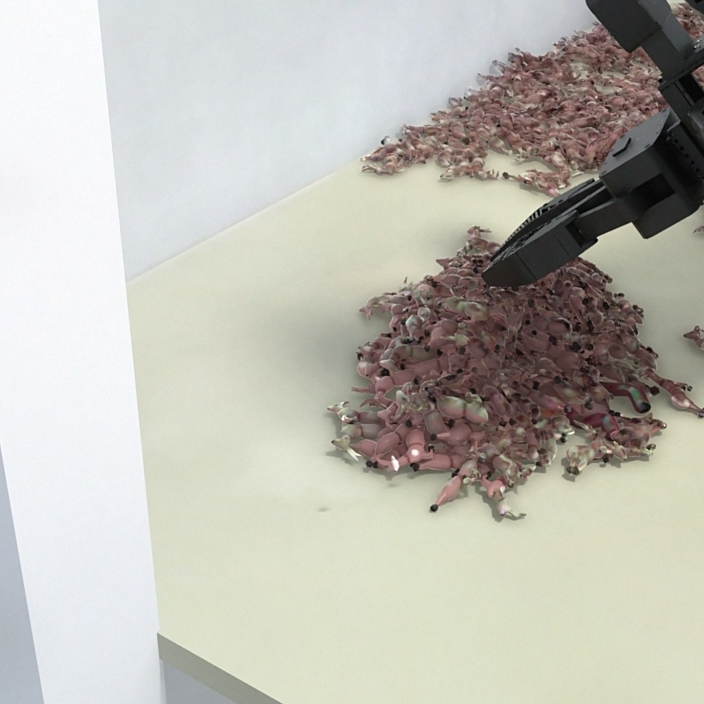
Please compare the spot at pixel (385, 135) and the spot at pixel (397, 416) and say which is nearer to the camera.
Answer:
The spot at pixel (397, 416).
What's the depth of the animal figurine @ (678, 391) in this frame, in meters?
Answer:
1.010 m.
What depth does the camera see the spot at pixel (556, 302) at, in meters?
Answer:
1.052 m.
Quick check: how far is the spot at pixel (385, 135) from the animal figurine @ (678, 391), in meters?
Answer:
0.468 m.
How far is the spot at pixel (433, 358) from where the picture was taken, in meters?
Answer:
1.014 m.
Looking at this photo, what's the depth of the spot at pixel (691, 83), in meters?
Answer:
0.925 m.
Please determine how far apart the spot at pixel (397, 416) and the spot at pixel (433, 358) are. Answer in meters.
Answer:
0.098 m.
